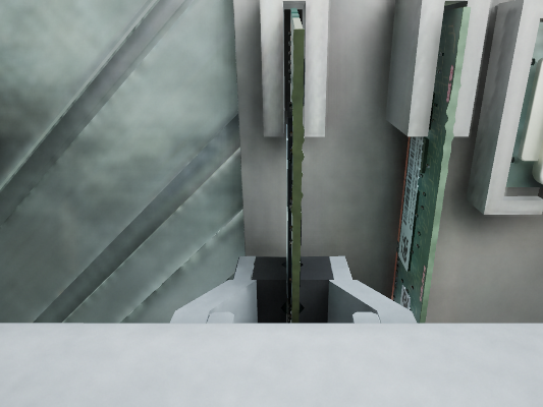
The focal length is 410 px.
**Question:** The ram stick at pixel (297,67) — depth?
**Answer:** It's 69 mm away.

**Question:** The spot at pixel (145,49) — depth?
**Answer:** It's 138 mm away.

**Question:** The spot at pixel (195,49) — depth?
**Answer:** It's 125 mm away.

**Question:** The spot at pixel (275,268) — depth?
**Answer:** It's 116 mm away.

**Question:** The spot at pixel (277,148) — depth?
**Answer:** It's 128 mm away.

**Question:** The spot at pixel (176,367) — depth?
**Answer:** It's 66 mm away.

